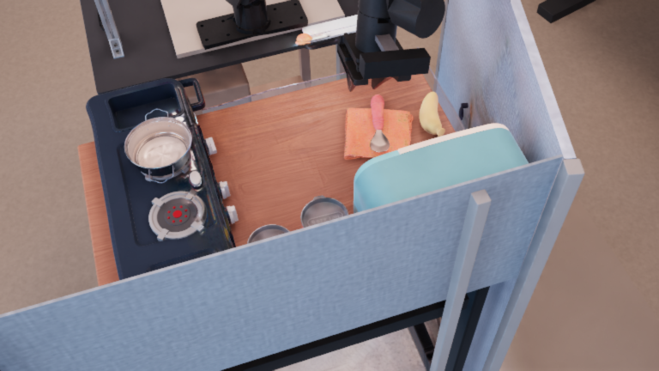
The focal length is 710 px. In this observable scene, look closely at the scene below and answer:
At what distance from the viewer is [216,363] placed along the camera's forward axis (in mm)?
1012

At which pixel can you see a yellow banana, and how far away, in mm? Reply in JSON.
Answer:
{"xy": [428, 121], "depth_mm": 1140}

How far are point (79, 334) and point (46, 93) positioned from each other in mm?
1593

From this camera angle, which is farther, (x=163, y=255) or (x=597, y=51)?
(x=597, y=51)

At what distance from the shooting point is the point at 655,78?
7.285ft

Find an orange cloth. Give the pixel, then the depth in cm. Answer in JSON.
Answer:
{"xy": [359, 140], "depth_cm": 114.7}

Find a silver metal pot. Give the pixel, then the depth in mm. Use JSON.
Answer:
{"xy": [168, 155], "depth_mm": 1082}

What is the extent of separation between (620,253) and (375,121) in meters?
1.008

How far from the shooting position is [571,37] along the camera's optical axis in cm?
234.0

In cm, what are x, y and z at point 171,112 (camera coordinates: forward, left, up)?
(118.4, 26.3, 12.0)

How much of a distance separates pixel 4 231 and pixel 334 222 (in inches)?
55.86

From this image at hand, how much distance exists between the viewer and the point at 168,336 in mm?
907

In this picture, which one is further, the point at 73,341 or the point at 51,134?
the point at 51,134

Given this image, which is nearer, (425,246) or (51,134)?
(425,246)

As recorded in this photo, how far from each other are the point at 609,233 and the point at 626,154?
28.9 cm

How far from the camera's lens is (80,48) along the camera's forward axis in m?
2.359

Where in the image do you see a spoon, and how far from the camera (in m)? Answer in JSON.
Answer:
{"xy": [379, 146], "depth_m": 1.138}

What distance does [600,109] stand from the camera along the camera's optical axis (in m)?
2.149

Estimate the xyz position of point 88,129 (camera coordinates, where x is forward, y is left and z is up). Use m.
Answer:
(2.145, 0.724, 0.169)

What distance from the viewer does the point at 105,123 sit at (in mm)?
1132

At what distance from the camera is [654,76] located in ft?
7.300
